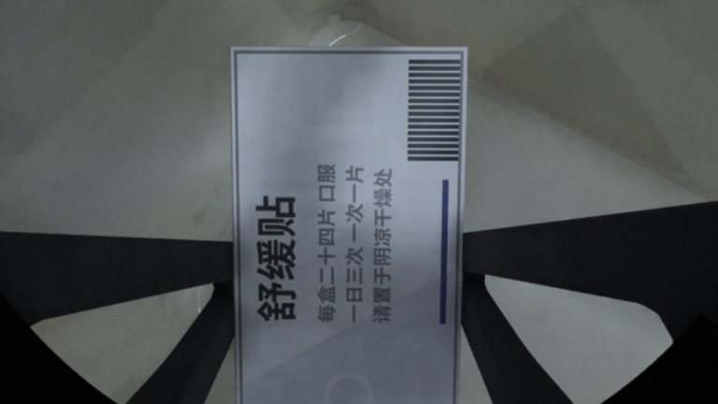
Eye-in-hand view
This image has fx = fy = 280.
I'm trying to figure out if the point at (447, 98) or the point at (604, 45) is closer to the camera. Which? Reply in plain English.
Should be the point at (447, 98).
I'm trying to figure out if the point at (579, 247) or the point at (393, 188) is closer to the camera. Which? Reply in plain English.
Should be the point at (579, 247).
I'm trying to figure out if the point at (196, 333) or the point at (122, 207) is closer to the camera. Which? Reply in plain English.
Should be the point at (196, 333).
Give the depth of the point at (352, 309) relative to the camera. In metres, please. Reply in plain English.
0.075 meters from the camera.
